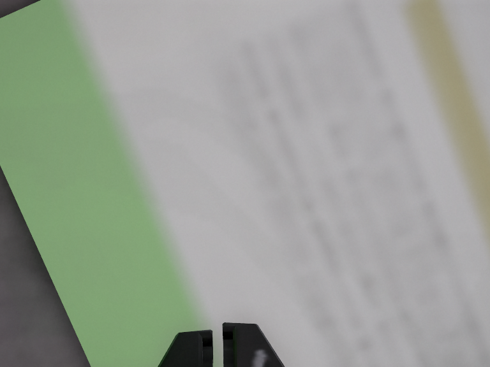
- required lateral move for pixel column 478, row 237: Right.
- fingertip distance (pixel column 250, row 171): 3.1 centimeters.
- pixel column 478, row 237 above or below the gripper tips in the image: Above.
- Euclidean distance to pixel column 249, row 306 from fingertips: 2.5 centimeters.
